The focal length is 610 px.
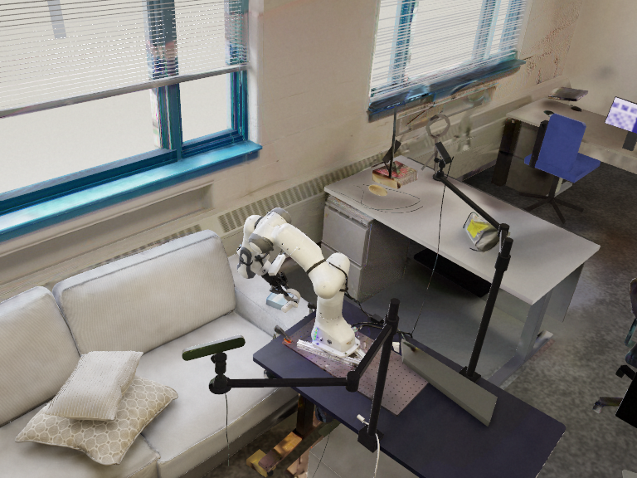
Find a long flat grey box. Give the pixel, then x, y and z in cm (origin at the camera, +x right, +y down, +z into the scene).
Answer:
(437,372), at (50.8, 56.8, 258.6)

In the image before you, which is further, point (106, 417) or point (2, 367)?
point (2, 367)

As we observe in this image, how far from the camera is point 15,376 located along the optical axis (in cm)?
265.4

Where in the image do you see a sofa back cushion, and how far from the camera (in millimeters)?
(167, 286), 3130 millimeters

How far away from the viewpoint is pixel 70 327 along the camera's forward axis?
285.4cm

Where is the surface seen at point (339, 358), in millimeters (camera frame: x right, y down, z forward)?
(92, 521, 2631)

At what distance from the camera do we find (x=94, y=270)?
9.764 ft

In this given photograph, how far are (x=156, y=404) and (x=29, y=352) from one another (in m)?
0.614

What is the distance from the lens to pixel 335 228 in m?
4.025

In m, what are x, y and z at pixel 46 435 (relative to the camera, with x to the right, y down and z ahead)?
(-1.121, 0.807, 2.492)

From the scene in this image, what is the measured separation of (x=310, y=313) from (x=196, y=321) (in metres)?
0.702

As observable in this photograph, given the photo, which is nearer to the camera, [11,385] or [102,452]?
[102,452]

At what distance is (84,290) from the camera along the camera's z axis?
2.875 metres

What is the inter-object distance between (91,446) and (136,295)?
812mm

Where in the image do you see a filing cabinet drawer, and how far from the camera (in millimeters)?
(342,238), 4011 millimeters

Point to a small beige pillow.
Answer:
(87, 384)

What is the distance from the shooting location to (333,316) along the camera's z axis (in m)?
2.595

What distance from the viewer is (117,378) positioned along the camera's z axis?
2548 mm

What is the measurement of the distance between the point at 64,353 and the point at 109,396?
1.668 ft

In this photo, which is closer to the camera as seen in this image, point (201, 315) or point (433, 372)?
point (433, 372)

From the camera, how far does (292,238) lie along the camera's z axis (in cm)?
246.6
